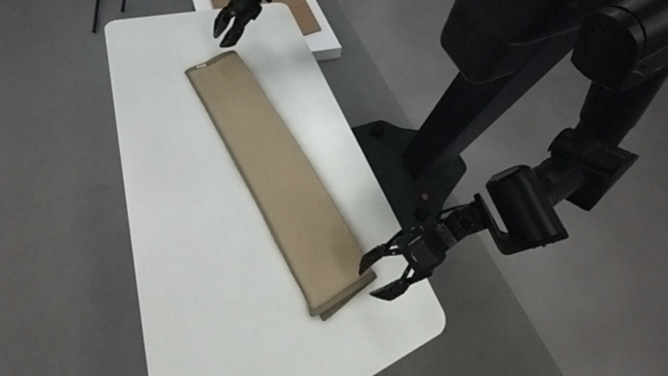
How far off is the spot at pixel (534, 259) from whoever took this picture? 1.56 m.
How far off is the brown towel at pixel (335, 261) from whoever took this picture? 0.67 m.
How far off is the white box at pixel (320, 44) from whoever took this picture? 1.87 m.
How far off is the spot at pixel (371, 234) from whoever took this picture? 0.72 m.
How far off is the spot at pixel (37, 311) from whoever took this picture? 1.27 m.
